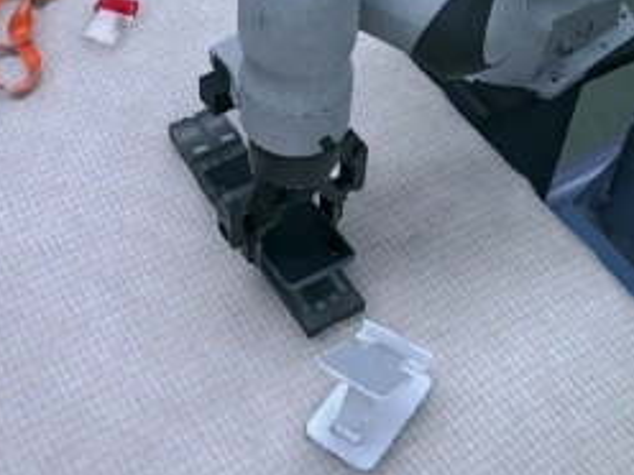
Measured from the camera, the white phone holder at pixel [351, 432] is 93.7 cm away.
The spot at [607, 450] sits 96.4 cm from the camera.
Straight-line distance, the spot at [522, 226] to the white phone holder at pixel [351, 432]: 29.3 cm.
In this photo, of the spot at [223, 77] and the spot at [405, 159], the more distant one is the spot at [405, 159].
